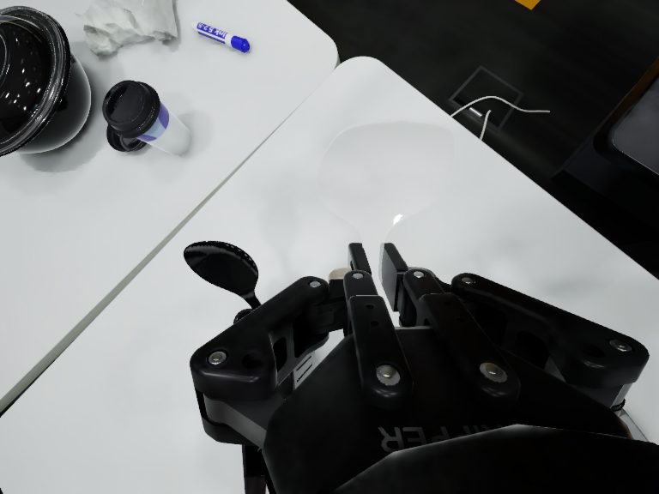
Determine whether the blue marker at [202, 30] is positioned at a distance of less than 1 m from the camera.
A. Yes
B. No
A
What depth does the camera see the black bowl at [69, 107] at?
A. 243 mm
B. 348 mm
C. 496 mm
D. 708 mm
C
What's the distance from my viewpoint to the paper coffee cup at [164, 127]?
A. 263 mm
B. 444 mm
B
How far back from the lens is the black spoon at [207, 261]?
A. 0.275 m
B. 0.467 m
A
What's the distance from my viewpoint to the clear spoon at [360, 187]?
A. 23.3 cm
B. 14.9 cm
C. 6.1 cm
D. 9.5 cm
B
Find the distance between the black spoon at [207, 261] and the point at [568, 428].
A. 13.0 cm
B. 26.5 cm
B
